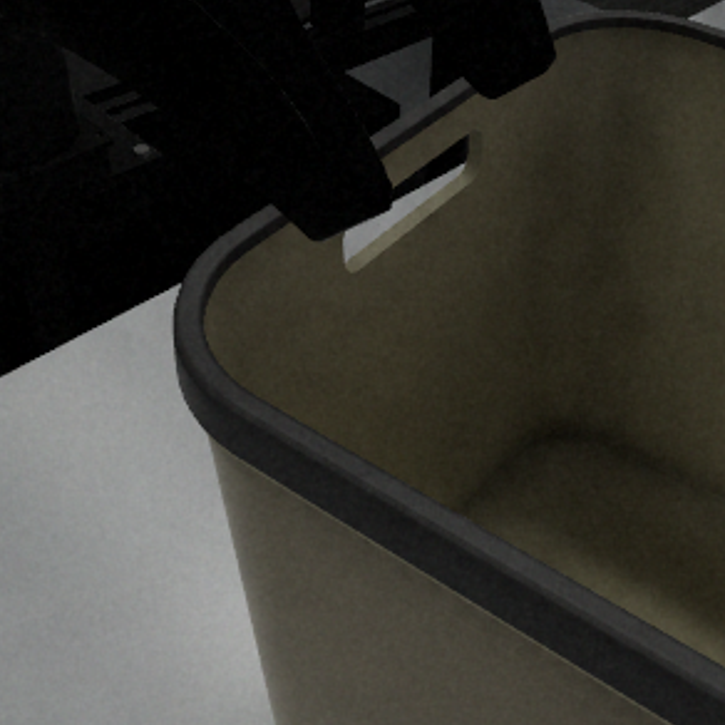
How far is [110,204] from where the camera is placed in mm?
645

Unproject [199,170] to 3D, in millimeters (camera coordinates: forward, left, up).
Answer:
(1074, 153, 185)

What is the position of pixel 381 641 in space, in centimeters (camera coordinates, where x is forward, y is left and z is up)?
(27.9, -0.6, -6.6)

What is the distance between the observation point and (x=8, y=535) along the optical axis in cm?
49.4

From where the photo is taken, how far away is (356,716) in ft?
1.05

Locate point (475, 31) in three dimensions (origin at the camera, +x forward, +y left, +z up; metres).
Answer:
(0.234, -0.024, 0.072)

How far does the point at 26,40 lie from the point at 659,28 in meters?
0.32

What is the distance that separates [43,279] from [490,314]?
68.8 centimetres

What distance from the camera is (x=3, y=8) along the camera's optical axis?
19.4cm

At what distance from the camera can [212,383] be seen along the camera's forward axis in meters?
0.26

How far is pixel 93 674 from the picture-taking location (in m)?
0.45

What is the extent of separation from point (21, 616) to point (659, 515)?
0.26 m

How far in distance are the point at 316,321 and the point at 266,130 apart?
14.7 centimetres

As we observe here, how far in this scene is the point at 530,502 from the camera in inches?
19.56

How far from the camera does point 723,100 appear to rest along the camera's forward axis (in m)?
0.40

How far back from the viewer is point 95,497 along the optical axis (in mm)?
507
